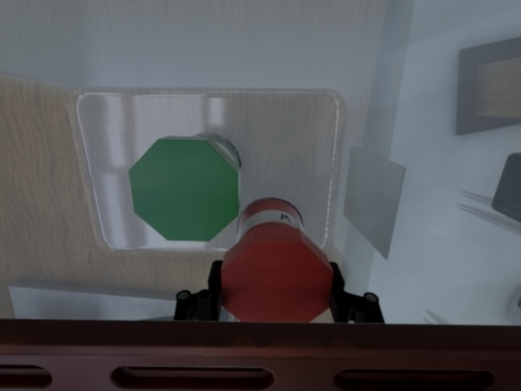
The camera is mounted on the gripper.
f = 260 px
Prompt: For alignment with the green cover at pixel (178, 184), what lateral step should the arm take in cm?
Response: left 5.4 centimetres

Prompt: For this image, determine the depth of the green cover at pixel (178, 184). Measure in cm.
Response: 14.3 centimetres

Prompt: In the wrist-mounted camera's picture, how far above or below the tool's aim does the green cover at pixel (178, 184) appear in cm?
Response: up 5.6 centimetres

